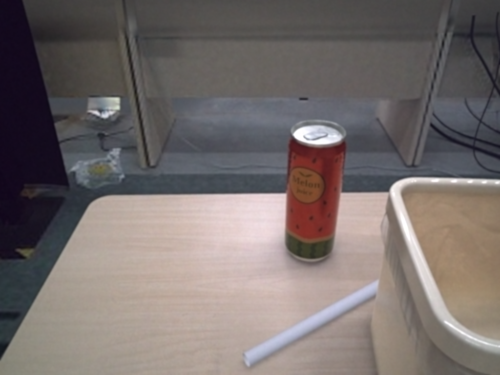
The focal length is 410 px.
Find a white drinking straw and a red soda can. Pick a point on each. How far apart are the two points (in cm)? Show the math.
White drinking straw: at (262, 348), depth ≈ 34.9 cm
Red soda can: at (314, 147), depth ≈ 37.2 cm
Gap in the image plane ≈ 18.2 cm
Depth gap = 37.2 − 34.9 = 2.3 cm
Total distance = √(gap in the image plane² + depth gap²) = √(18.2² + 2.3²) = 18.3 cm
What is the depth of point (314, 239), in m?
0.43
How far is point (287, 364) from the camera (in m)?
0.35
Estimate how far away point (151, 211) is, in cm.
53.6
